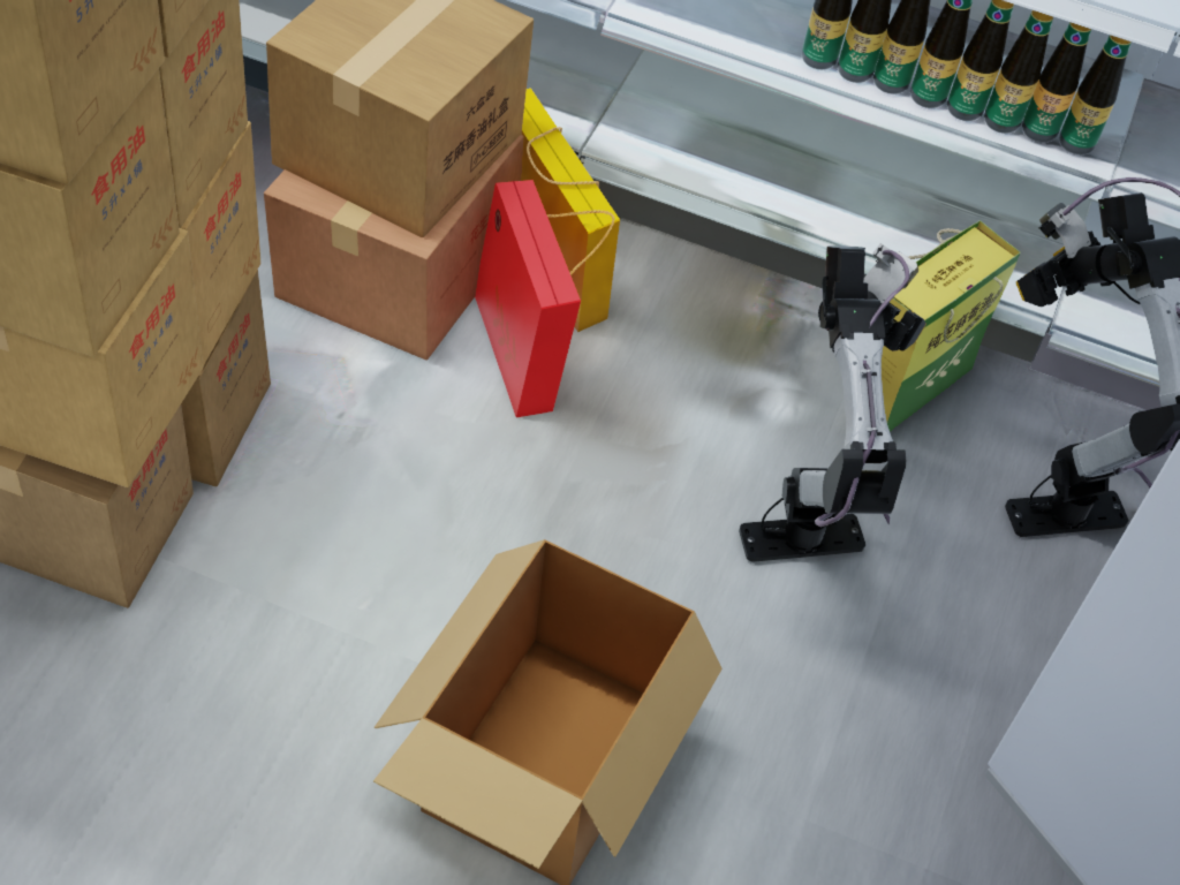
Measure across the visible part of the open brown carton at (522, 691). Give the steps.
True span ≈ 36.4 cm
Endpoints: (434, 641), (663, 771)
Span in the image = √((663 − 434)² + (771 − 641)²) = 263 px
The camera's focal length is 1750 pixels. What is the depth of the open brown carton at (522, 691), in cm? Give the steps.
Distance = focal length × true span / span in the image = 1750 × 36.4 / 263 = 242.2 cm
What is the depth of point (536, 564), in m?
2.481
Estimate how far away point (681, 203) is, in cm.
315.8
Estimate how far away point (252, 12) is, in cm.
334.6
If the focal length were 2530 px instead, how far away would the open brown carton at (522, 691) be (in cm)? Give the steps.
Distance = focal length × true span / span in the image = 2530 × 36.4 / 263 = 350.2 cm
